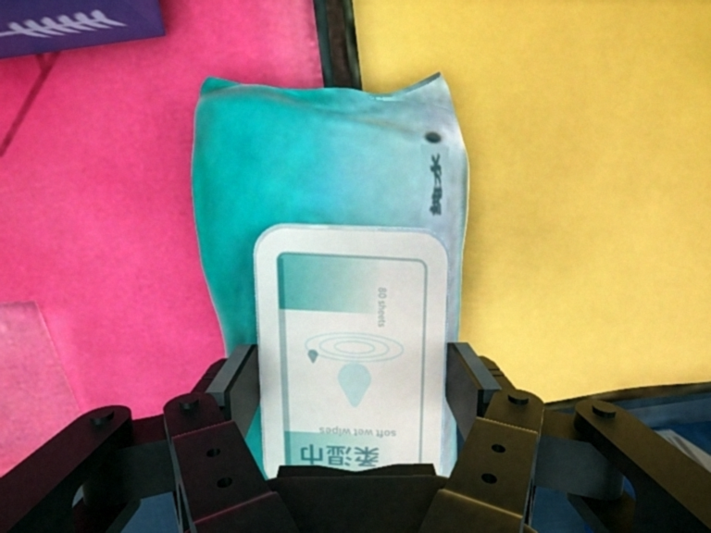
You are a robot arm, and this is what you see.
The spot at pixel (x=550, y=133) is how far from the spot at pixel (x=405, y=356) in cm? 10.9
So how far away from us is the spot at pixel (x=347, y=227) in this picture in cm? 13.8
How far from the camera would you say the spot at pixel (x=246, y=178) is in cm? 14.0
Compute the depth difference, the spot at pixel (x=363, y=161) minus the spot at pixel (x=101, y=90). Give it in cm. -2.7
